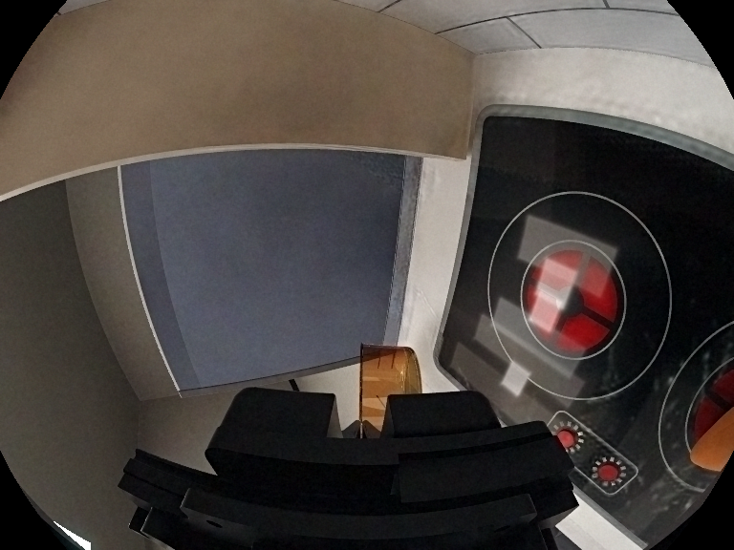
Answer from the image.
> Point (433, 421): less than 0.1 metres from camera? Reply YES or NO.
YES.
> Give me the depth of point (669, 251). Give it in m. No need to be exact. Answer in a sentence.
It's 0.07 metres away.
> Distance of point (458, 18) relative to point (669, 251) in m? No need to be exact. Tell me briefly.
About 0.14 metres, straight-line.
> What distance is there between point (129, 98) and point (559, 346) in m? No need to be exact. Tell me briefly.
About 0.23 metres.
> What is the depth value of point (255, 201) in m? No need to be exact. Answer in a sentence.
It's roughly 0.30 metres from the lens.
